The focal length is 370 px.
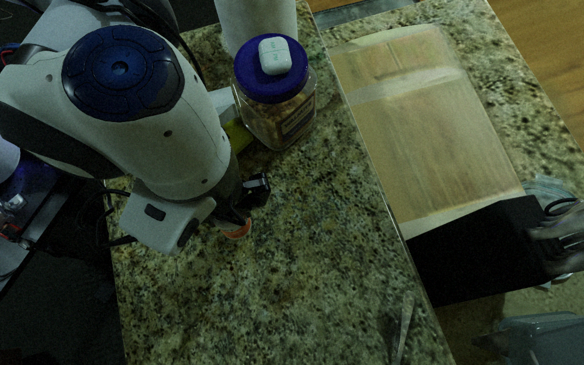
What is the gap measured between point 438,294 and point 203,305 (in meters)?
0.40

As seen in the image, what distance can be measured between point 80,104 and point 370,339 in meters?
0.53

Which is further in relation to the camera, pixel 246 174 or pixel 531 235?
pixel 246 174

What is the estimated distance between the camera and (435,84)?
2.733 feet

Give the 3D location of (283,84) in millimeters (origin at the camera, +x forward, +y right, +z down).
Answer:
(539, -13, -145)

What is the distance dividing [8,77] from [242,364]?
1.628 ft

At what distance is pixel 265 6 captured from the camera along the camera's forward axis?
1.938 feet

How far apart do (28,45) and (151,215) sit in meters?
0.16

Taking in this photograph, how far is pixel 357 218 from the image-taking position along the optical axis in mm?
644

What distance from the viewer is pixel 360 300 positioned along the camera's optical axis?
0.60 m

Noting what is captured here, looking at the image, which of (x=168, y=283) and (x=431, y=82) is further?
(x=431, y=82)

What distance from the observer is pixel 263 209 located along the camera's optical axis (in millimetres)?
657

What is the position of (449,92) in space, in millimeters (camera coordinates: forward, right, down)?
(825, 356, -204)

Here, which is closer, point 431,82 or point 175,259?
point 175,259

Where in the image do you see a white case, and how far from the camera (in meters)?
(278, 57), 0.528 meters

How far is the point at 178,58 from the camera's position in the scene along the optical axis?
237 mm

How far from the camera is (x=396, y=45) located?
0.87m

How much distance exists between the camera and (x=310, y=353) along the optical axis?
57.7 centimetres

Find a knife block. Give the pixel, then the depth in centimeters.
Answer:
(522, 231), 52.8 centimeters
